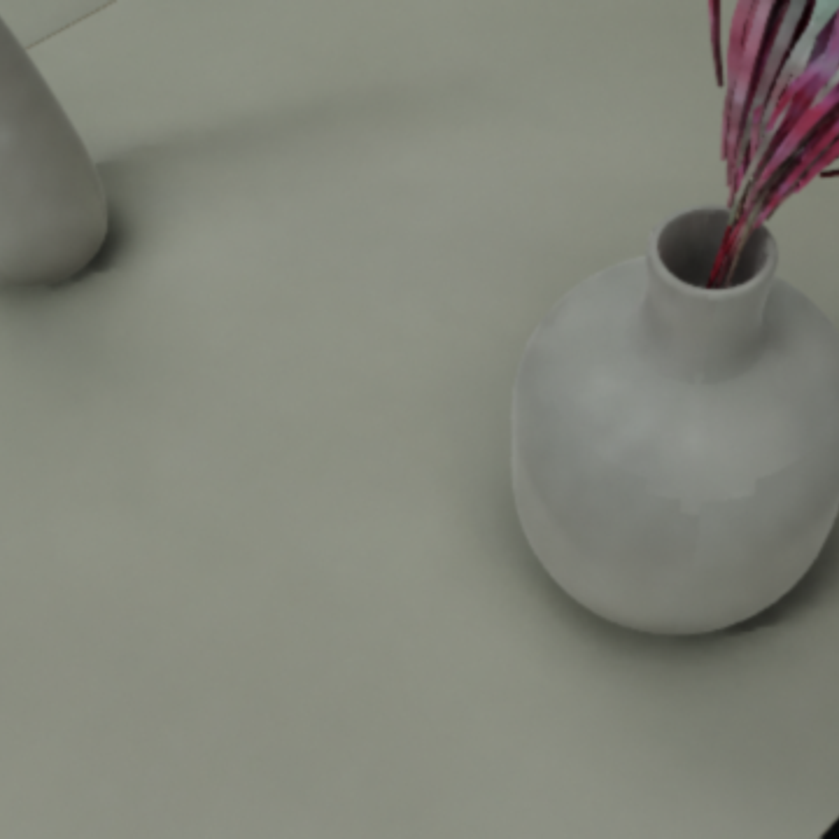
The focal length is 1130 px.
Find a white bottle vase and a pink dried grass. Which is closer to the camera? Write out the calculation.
White bottle vase: at (749, 436), depth: about 21.9 cm
Pink dried grass: at (781, 92), depth: about 18.1 cm
Comparison: 18.1 < 21.9
Closer to the camera: pink dried grass
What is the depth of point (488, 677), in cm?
26.9
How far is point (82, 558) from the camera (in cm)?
29.6
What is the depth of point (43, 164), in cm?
31.8
